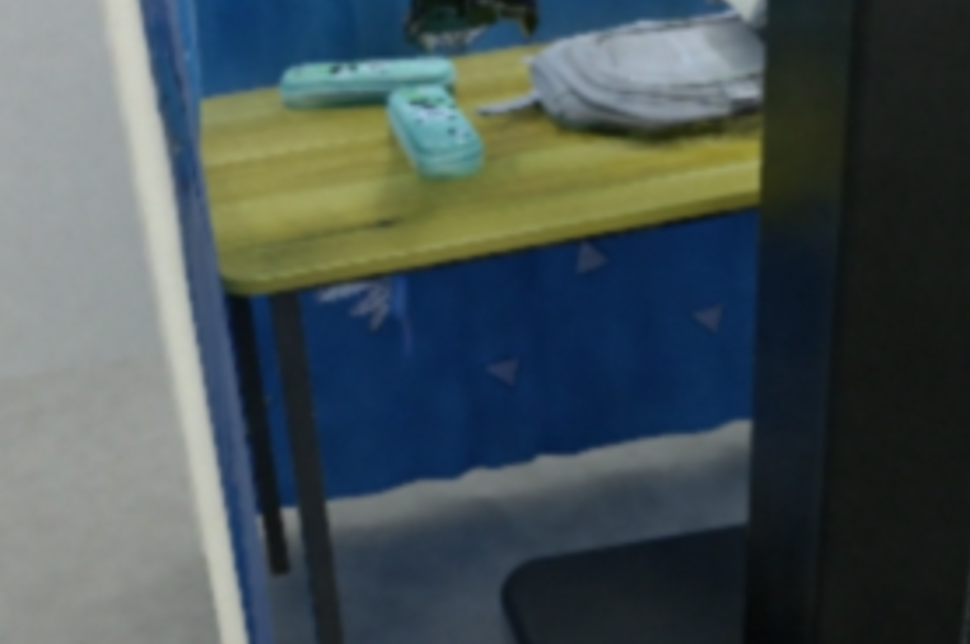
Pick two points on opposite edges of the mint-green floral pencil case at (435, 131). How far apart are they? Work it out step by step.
Real span ≈ 7.8 cm
Opposite edges: (402, 148), (465, 117)
Span in the image = sqrt((465 - 402)^2 + (148 - 117)^2) = 70 px
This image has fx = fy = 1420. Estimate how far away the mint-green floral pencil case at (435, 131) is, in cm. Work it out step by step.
Depth = focal length * real span / span in the image = 1420 * 7.8 / 70 = 158.2 cm
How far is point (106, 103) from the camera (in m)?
2.63
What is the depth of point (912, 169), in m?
1.09
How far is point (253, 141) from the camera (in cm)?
172.0
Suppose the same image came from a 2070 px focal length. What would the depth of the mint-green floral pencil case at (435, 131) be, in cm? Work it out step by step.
Depth = focal length * real span / span in the image = 2070 * 7.8 / 70 = 230.7 cm
